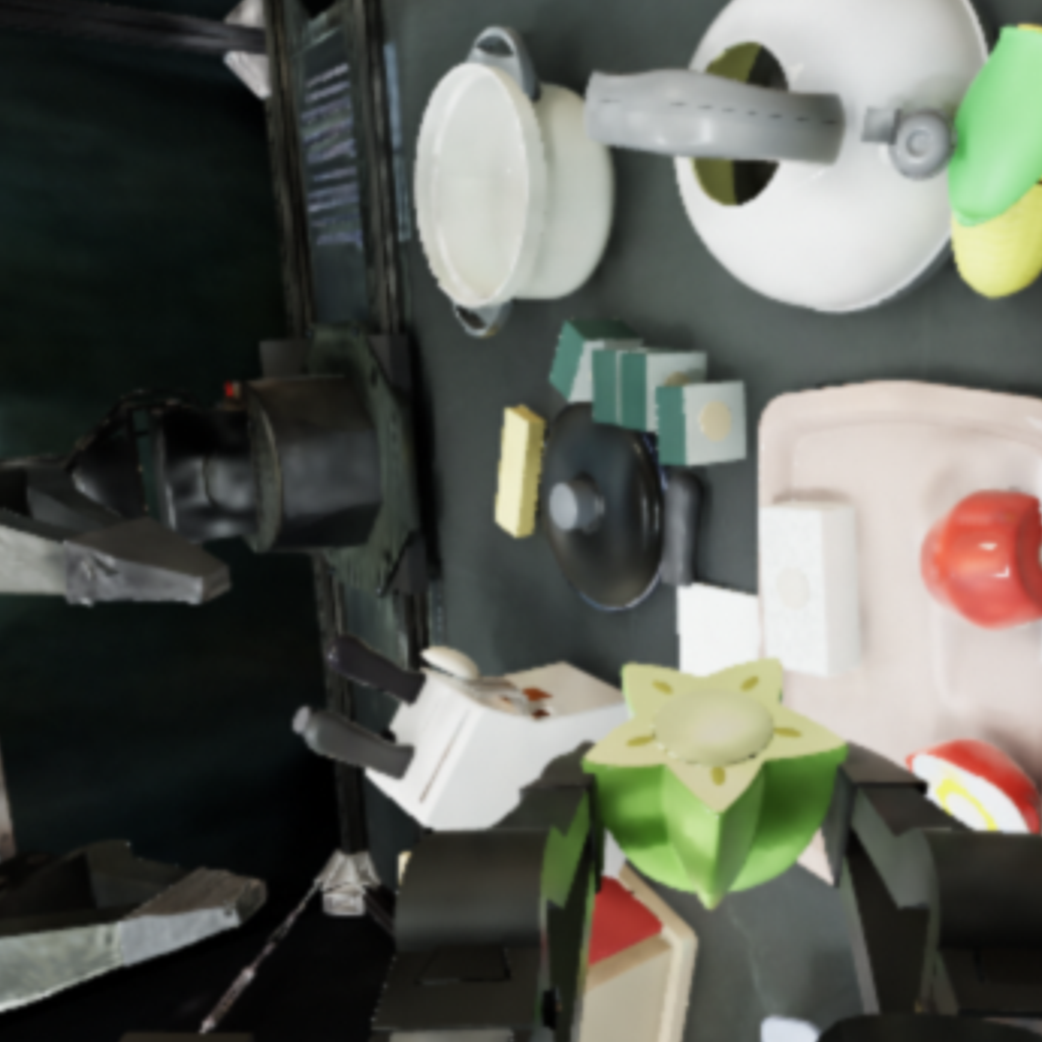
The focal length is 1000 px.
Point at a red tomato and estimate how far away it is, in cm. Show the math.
Position in the image: (1013, 584)
Endpoints: (976, 489), (992, 631)
Apparent size = sqrt((992 - 976)^2 + (631 - 489)^2) = 143 px
Physical size ≈ 5.1 cm
Depth = focal length * physical size / apparent size = 1000 * 5.1 / 143 = 35.7 cm
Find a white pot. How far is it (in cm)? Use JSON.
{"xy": [481, 221], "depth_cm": 57.7}
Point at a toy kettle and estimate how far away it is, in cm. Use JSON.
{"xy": [789, 176], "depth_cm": 33.5}
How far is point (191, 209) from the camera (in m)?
0.84
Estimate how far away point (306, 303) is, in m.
0.85
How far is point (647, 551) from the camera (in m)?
0.53
